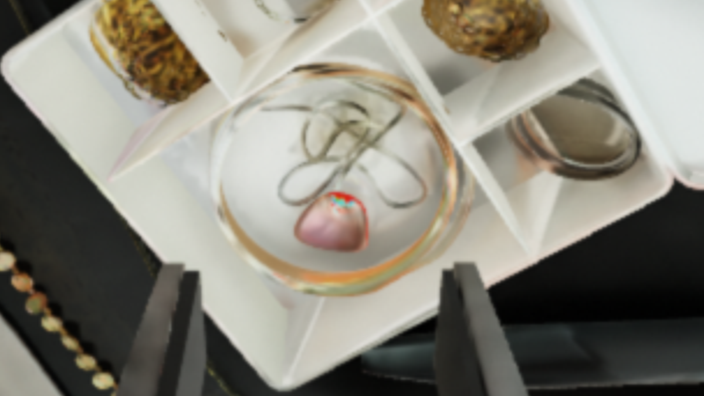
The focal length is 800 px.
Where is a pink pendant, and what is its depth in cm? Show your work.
Location: (332, 218)
Opposite edges: (280, 181), (395, 152)
Apparent span = √((395 - 280)² + (181 - 152)²) = 119 px
True span ≈ 3.2 cm
Depth = focal length · true span / apparent span = 800 · 3.2 / 119 = 21.5 cm
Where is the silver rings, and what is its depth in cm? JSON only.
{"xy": [598, 135], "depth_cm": 19.9}
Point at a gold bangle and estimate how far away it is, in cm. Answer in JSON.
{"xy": [357, 288], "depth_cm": 21.8}
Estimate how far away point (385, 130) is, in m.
0.210
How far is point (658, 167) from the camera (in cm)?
18.8
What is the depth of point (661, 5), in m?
0.160
